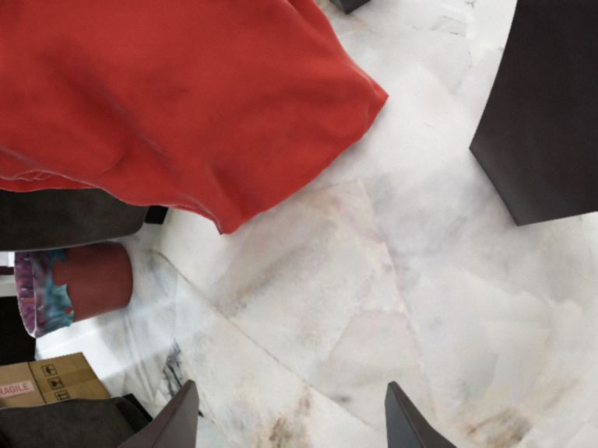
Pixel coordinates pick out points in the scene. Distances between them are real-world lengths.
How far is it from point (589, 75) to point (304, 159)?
347 millimetres

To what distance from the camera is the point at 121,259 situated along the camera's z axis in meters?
0.673

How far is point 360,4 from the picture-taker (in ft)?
1.506

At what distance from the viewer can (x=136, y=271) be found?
0.688 meters

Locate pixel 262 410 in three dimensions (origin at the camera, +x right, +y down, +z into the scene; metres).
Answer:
(-0.074, 0.381, 0.506)

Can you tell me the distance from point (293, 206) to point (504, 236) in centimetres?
34.8

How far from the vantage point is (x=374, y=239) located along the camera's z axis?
441 mm

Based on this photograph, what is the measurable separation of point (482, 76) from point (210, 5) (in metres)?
0.430

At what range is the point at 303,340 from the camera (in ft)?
1.575

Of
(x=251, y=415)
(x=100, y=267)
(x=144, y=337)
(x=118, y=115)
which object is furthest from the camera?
(x=144, y=337)

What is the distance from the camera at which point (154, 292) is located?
0.651 meters

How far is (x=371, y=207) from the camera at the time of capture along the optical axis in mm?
446

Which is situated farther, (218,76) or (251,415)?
(251,415)

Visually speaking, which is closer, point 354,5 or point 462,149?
point 462,149

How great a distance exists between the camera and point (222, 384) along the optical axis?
0.551 metres

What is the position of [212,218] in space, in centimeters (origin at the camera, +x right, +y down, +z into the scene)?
(-14.6, -0.9, 47.7)

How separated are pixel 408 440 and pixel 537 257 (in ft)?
1.357
